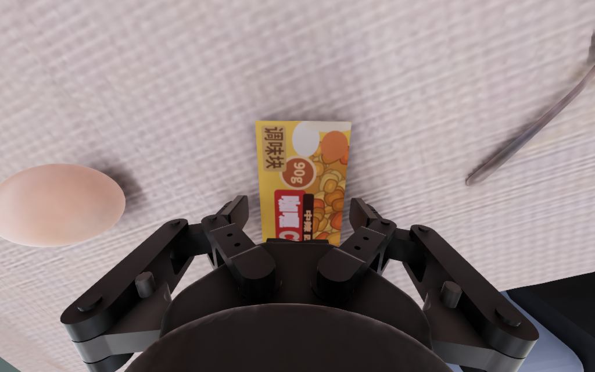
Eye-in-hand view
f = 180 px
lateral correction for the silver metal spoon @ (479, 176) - right
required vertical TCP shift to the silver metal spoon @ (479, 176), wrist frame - up 0.9 inches
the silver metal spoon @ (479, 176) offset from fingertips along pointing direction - 0.3 inches
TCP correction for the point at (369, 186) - right 2.5 inches and up 0.5 inches
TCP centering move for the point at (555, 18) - right 6.9 inches and up 5.3 inches
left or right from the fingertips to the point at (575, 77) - right
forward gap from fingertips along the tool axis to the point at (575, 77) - 0.5 inches
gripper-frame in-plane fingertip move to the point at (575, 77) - right 8.0 inches and up 3.9 inches
